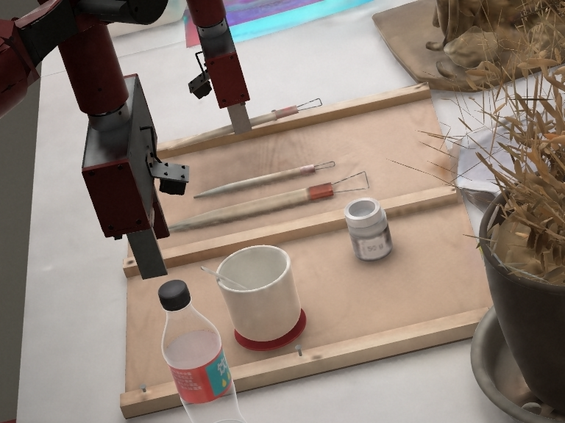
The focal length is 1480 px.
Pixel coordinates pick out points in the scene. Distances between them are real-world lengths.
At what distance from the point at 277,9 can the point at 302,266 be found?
26.72 inches

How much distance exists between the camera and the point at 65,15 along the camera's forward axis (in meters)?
1.20

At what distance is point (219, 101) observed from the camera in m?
1.95

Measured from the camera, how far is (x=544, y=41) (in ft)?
6.85

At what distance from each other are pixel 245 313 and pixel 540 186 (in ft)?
1.40

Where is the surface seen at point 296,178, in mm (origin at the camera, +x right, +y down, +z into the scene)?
(20, -45, 2019)

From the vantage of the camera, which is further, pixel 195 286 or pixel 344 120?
pixel 344 120

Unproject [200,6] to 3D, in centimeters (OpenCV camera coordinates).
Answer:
(-10.8, -27.0, 193.8)

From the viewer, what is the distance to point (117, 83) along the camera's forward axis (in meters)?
1.31

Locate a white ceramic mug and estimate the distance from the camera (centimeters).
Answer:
[248,310], 170.3 centimeters

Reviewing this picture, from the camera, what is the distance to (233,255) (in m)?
1.75

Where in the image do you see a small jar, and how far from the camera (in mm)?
(372, 249), 1819 mm

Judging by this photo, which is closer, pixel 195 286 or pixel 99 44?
pixel 99 44

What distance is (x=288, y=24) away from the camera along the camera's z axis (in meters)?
2.39

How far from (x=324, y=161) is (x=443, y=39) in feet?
1.00

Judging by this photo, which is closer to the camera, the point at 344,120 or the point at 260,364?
the point at 260,364

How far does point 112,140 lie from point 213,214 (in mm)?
667

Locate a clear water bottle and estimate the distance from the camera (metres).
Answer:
[182, 344], 1.488 metres

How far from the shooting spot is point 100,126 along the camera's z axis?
1.33 m

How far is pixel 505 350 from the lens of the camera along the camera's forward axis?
5.399 ft

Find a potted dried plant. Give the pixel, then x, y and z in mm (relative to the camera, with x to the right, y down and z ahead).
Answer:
(505, 240), at (228, 30, 1517)
